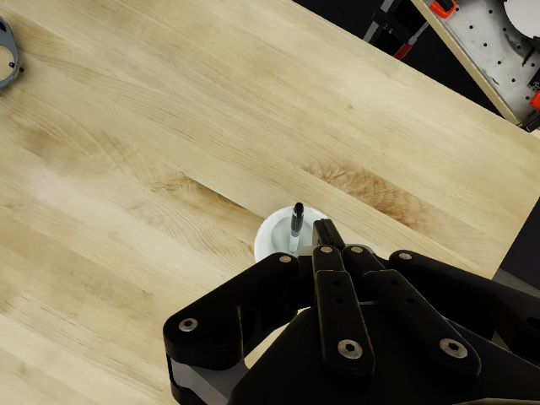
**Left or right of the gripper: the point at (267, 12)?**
left

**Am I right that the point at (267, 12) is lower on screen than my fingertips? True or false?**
false

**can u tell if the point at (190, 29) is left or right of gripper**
left

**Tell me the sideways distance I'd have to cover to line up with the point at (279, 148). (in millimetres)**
left 12 millimetres

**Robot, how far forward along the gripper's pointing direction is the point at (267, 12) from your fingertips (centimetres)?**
31.3 centimetres

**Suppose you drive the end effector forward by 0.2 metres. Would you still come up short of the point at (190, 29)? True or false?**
true

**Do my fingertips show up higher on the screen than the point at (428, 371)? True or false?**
true

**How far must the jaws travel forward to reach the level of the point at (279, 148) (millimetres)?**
254 millimetres

